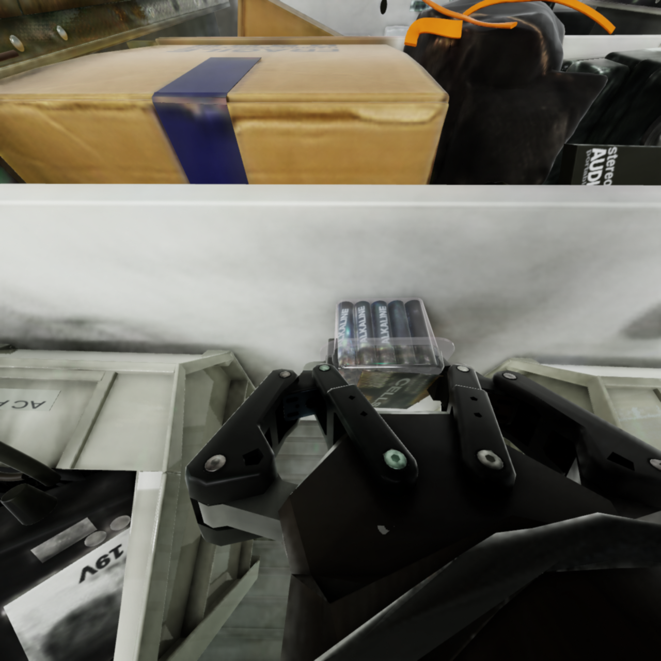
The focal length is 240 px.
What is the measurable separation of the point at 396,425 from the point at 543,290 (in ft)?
0.407

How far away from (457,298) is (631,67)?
44.8 cm

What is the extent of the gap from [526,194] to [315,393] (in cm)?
12.4

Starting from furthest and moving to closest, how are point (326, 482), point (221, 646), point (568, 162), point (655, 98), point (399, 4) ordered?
point (399, 4), point (221, 646), point (655, 98), point (568, 162), point (326, 482)

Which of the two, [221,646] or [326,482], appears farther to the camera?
[221,646]

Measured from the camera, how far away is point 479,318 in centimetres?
16.0

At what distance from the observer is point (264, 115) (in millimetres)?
161

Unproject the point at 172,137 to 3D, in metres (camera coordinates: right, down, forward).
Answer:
(-0.111, -0.137, 0.171)

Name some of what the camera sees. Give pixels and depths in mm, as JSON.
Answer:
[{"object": "battery pack", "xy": [397, 377], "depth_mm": 126}]

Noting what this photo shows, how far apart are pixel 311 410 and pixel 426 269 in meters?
0.092

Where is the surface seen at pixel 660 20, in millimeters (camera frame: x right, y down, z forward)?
(630, -592, 463)

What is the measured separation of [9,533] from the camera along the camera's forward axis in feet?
0.346

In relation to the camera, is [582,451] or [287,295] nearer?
[582,451]

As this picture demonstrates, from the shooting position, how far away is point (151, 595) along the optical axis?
0.103 m

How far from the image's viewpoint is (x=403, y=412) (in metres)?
0.091

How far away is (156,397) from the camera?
13.7cm

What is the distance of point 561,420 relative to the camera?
0.284ft

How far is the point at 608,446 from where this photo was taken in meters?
0.072
